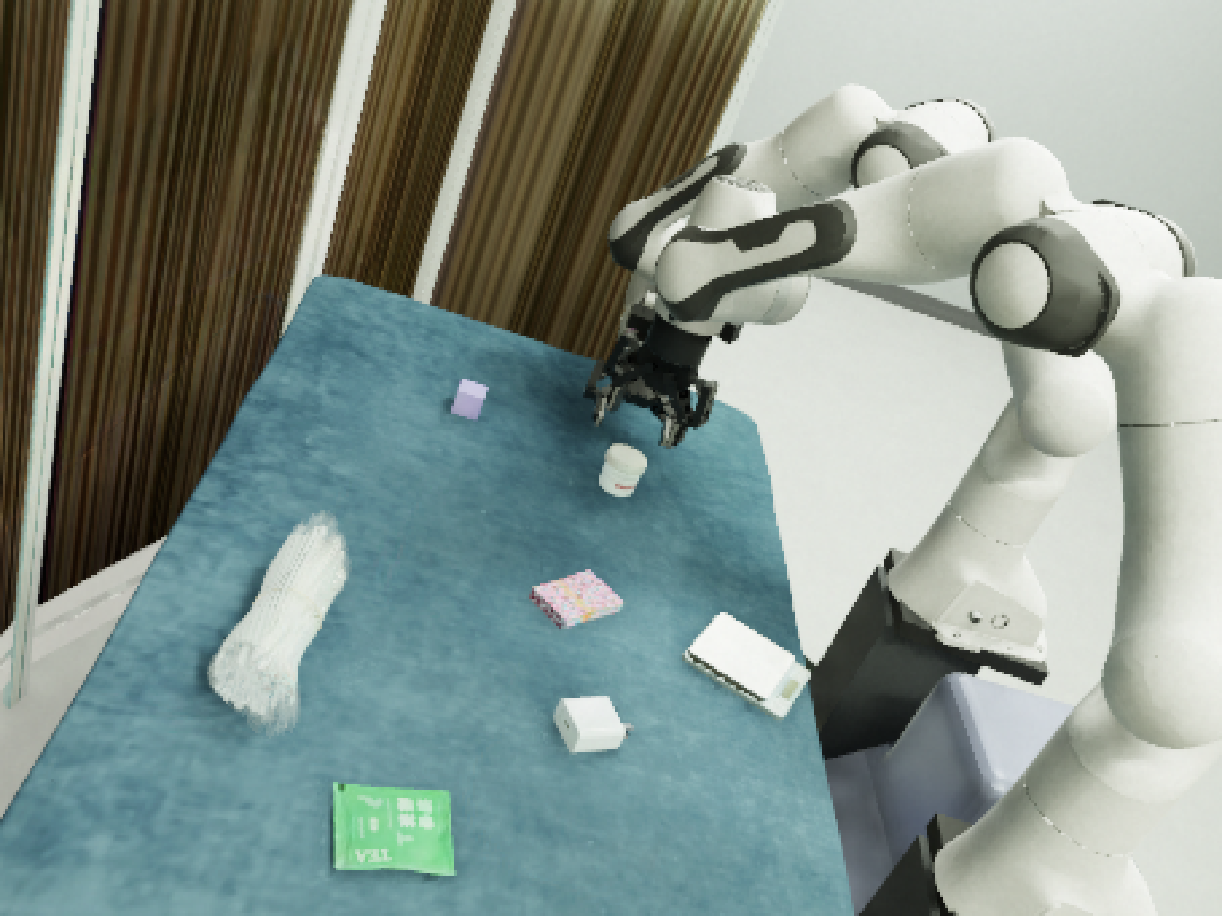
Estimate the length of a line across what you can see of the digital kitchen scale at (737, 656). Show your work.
Real size ≈ 12.7 cm
Edges: (700, 634), (797, 696)
Size in the image = √((797 − 700)² + (696 − 634)²) = 115 px
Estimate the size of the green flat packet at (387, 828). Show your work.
Real size ≈ 9.6 cm
Edges: (336, 825), (450, 832)
Size in the image = √((450 − 336)² + (832 − 825)²) = 114 px
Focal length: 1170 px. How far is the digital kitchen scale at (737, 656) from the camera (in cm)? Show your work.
Depth = focal length × real size / size in the image = 1170 × 12.7 / 115 = 129.2 cm
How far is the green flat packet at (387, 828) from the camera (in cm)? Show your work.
Depth = focal length × real size / size in the image = 1170 × 9.6 / 114 = 98.5 cm
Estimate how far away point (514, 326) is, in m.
2.47
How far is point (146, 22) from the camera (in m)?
1.38
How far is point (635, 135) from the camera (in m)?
2.27
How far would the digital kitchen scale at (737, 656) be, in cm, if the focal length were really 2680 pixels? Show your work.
Depth = focal length × real size / size in the image = 2680 × 12.7 / 115 = 296.0 cm
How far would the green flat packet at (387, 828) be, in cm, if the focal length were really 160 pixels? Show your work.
Depth = focal length × real size / size in the image = 160 × 9.6 / 114 = 13.5 cm
